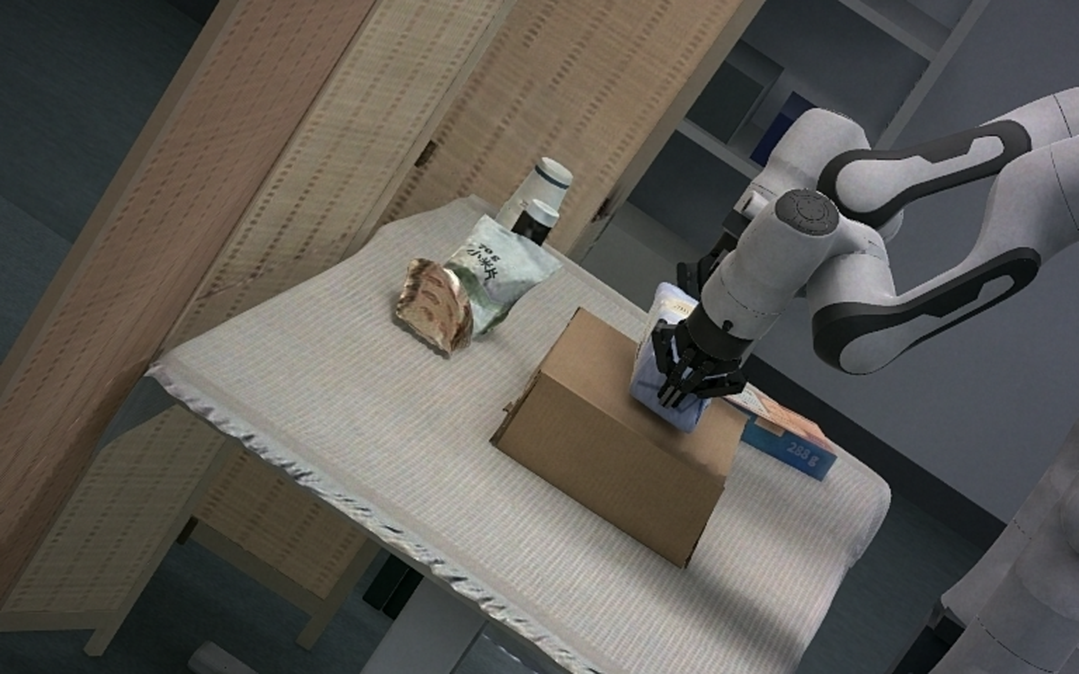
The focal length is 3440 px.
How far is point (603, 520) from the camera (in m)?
3.918
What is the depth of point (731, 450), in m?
4.066
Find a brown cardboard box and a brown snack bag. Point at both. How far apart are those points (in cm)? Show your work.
Brown cardboard box: pixel (592, 455), depth ≈ 390.9 cm
Brown snack bag: pixel (440, 288), depth ≈ 416.8 cm
Gap across the image ≈ 26.5 cm
Depth gap = 416.8 − 390.9 = 25.9 cm
Straight-line distance = √(gap across the image² + depth gap²) = √(26.5² + 25.9²) = 37.1 cm
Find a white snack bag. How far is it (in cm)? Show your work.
Location: (503, 260)
Edge pixels: (463, 243), (517, 300)
Apparent size = √((517 − 463)² + (300 − 243)²) = 79 px
Actual size ≈ 9.9 cm
Distance from the camera = focal length × actual size / apparent size = 3440 × 9.9 / 79 = 431.1 cm
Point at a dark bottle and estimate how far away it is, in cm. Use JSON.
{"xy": [534, 226], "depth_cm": 426.6}
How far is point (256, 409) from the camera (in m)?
3.579
